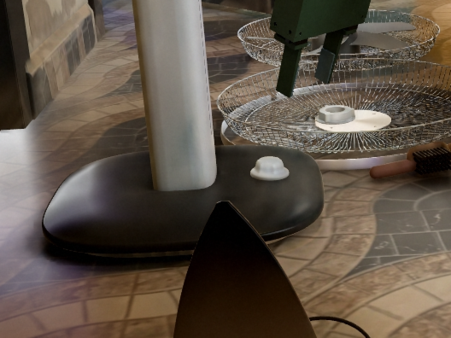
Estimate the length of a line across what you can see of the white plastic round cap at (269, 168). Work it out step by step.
Physical size ≈ 4.4 cm
Edge pixels: (252, 168), (286, 168)
Apparent size = 286 - 252 = 34 px
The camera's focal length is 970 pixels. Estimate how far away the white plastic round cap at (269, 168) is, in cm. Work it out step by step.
Depth = focal length * physical size / apparent size = 970 * 4.4 / 34 = 125.5 cm
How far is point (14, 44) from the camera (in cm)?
160.5
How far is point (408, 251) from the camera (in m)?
1.11
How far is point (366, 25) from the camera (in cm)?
209.8
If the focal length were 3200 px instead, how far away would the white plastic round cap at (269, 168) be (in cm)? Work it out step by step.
Depth = focal length * physical size / apparent size = 3200 * 4.4 / 34 = 414.1 cm
